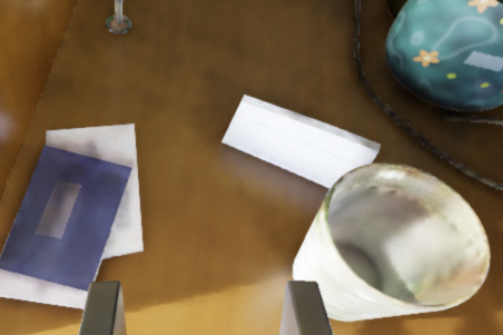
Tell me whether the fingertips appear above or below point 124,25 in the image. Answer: below
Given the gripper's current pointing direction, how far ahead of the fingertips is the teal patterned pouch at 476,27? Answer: 21.5 cm
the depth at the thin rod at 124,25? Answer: 36.1 cm
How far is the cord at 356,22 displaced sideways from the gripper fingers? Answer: right 13.4 cm
